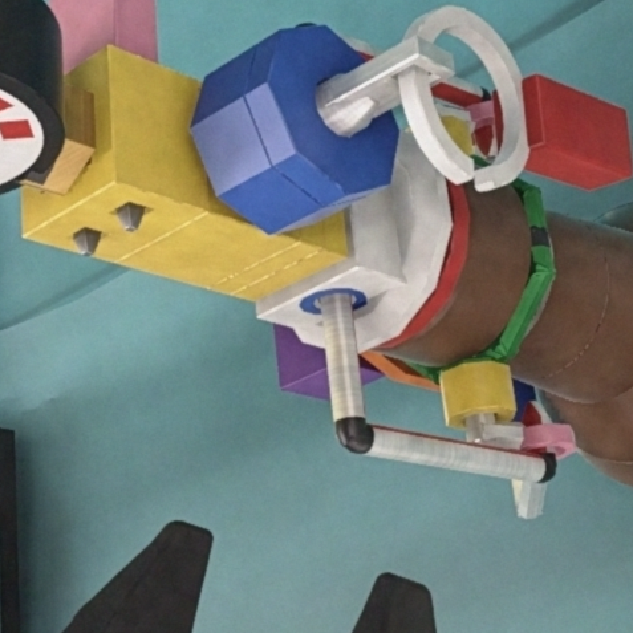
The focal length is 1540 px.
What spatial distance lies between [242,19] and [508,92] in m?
0.392

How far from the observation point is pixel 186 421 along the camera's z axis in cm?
62.0

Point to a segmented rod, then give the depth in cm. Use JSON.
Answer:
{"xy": [477, 458], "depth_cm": 30.6}

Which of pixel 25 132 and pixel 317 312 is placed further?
pixel 317 312

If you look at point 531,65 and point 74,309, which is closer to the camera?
point 531,65

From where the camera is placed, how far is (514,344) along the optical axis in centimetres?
31.6

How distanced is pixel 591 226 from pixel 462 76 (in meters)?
0.213

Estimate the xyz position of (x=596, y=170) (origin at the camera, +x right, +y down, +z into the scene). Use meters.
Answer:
(0.051, -0.026, 0.279)

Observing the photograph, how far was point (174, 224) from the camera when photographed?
0.266 meters

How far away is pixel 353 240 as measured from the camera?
287mm

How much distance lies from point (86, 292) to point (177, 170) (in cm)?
43.4

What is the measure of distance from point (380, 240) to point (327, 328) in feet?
0.064

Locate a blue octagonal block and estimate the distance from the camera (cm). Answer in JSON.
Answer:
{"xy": [309, 181], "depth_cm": 25.3}

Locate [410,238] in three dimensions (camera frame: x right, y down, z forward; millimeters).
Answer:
(18, -15, 294)

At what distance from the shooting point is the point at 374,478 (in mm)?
540

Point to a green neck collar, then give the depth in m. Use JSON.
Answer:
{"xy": [457, 382], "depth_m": 0.317}

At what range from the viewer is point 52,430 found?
0.685 meters

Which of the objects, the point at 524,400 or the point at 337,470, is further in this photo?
the point at 337,470

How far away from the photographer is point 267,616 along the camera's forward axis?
0.565 metres

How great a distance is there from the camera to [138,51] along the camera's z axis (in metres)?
0.268
